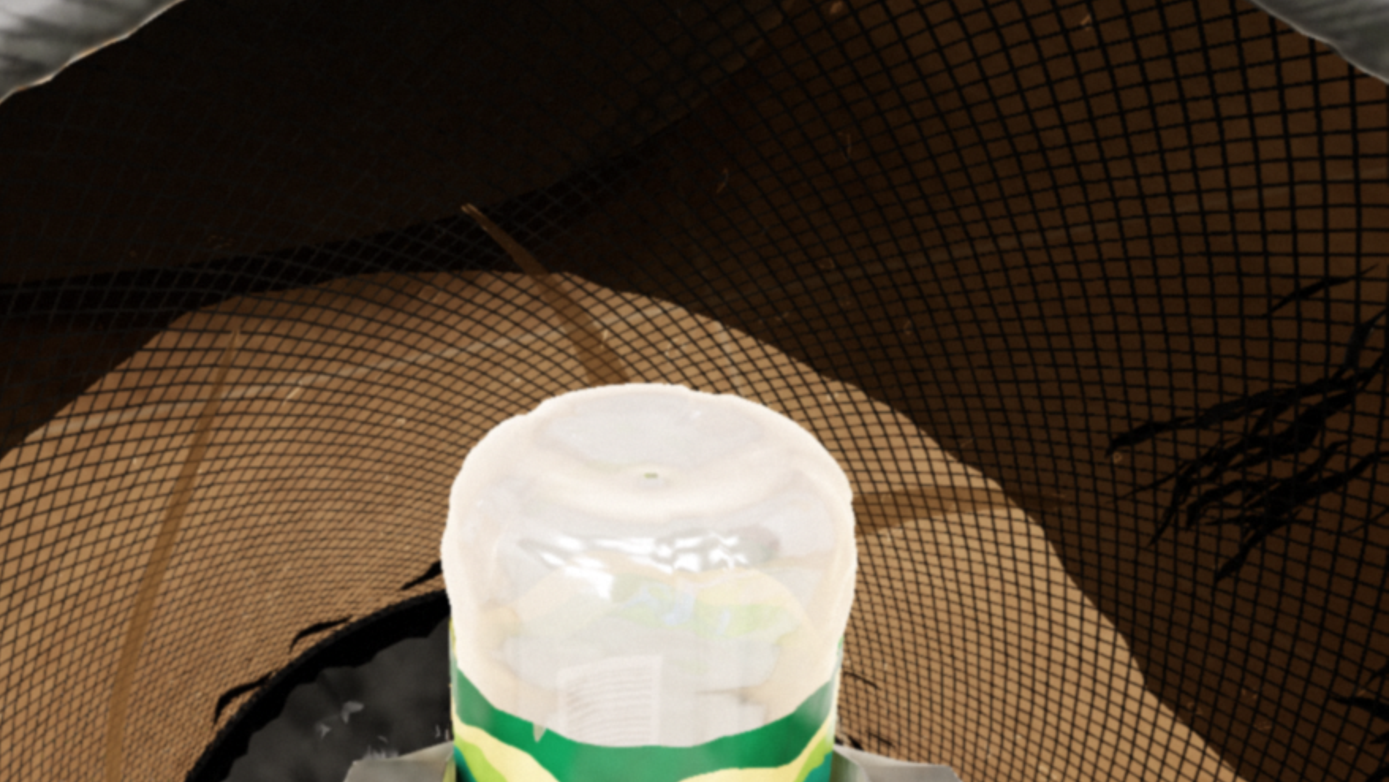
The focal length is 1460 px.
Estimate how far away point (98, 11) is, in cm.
12.8
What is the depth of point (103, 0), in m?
0.128
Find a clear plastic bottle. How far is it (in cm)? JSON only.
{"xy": [695, 546], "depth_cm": 17.1}
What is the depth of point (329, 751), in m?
0.341
